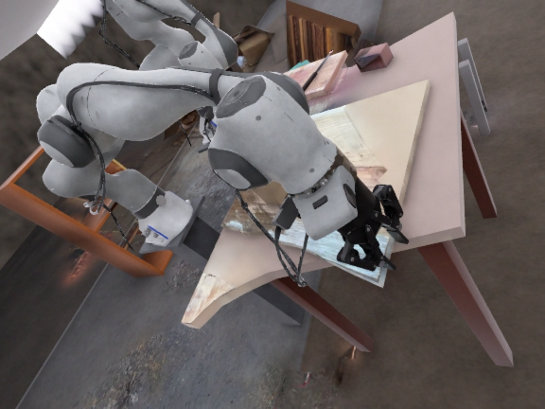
- distance camera the spot at 507,405
- 95.9 centimetres
- Let me know the depth of the spot at 521,227.
- 122.7 centimetres
- Which one is closer to the lens, the pinkish block at 376,61 or the spot at 460,320, in this image?
- the pinkish block at 376,61
- Checking: how far is the spot at 131,27 from the wooden board at 322,87?
- 64.6 centimetres
- Let me know the depth of the wooden board at 322,87.
- 106.1 centimetres
- Say whether the spot at 315,154 sits closer to the lens than the spot at 131,27 does. Return a boolean.
- true
